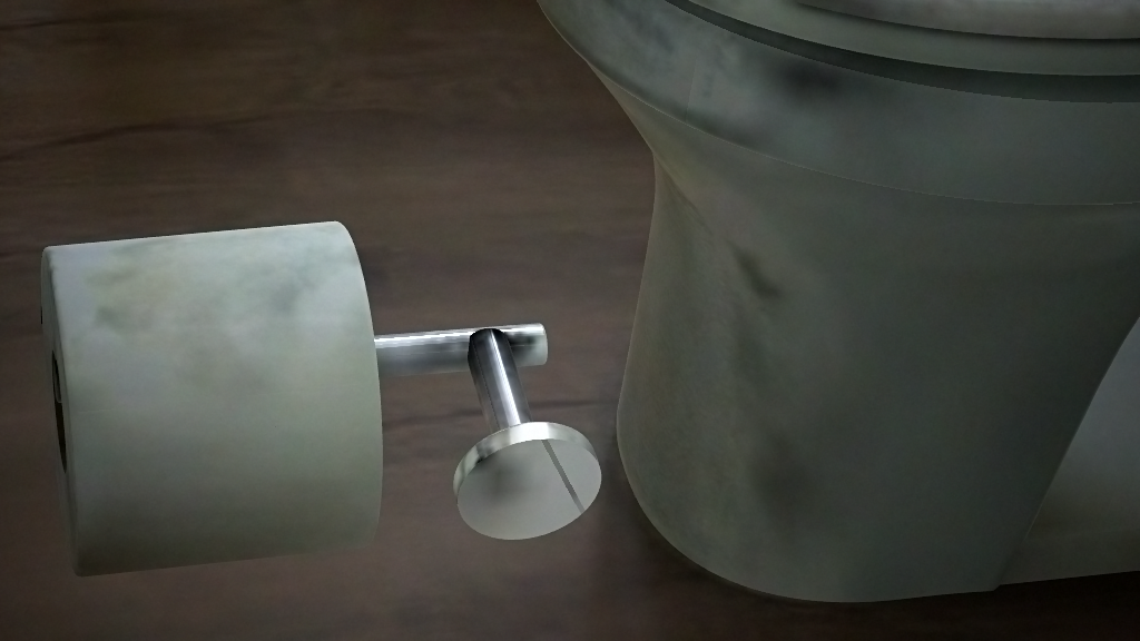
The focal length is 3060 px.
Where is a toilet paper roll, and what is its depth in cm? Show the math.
Position in the image: (236, 463)
Edge pixels: (198, 233), (230, 560)
Size in pixels = √((230 − 198)² + (560 − 233)²) = 329 px
Physical size ≈ 11.3 cm
Distance = focal length × physical size / size in pixels = 3060 × 11.3 / 329 = 105.1 cm
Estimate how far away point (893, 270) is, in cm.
152.0
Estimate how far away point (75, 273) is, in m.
1.03
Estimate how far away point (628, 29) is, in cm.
140.3
